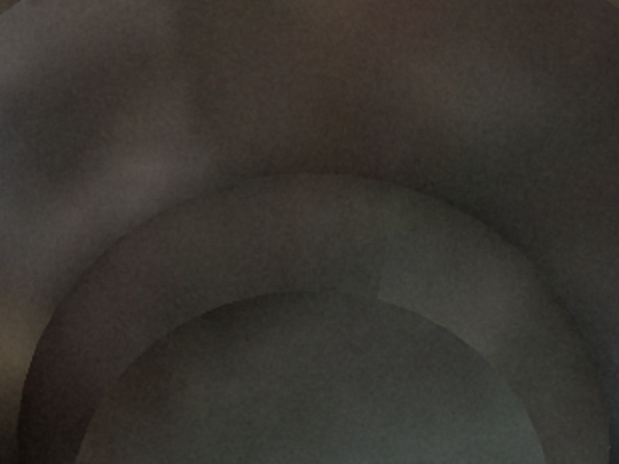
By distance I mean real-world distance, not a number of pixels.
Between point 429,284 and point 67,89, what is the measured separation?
0.54 inches

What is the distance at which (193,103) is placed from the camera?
51mm

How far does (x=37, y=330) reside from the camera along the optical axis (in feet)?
0.173

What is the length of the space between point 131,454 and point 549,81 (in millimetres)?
18

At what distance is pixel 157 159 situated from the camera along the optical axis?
5.1cm

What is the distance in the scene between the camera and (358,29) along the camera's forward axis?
0.165 ft

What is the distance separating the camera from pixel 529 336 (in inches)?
1.97

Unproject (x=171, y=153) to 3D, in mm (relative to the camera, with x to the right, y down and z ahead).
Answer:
(-5, -3, 51)

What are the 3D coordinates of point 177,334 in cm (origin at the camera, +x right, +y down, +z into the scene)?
(-0.4, 0.3, 4.8)

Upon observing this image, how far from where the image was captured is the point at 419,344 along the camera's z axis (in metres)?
0.048

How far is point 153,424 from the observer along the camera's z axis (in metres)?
0.049

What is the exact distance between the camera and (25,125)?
5.2 centimetres

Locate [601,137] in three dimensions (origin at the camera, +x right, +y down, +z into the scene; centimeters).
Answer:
(1.0, -0.3, 5.1)

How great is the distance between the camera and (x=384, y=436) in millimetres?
48
